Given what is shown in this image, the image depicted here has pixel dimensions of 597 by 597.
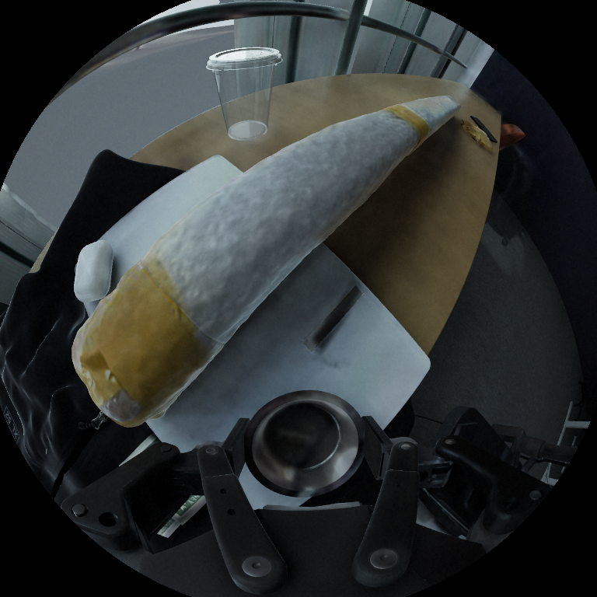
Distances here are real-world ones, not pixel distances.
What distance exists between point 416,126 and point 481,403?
4.693ft

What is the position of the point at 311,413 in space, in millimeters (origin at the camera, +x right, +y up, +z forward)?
(8, -69, 118)

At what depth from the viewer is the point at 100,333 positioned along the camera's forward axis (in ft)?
0.251

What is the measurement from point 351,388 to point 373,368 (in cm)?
2.2

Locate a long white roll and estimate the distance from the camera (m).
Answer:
(287, 221), 0.104 m

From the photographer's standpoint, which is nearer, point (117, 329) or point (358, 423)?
point (117, 329)

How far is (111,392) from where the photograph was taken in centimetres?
7.1

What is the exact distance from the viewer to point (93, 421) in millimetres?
115

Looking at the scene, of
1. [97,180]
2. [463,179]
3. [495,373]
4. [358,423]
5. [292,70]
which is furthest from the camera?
[495,373]

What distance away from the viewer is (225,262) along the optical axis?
0.310 feet

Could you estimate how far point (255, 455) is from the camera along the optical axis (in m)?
0.096

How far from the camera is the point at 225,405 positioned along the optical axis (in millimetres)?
131

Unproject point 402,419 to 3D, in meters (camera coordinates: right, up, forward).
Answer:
(0.085, -0.099, 0.146)

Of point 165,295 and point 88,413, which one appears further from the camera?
point 88,413

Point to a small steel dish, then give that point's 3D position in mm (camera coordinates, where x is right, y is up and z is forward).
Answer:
(288,457), at (-6, -97, 109)

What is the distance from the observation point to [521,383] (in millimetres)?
920

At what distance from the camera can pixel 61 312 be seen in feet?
0.439

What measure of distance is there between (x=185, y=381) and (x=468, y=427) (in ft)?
0.683

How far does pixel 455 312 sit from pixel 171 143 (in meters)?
1.322

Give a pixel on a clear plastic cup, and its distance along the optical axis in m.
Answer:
(244, 123), 0.196 m
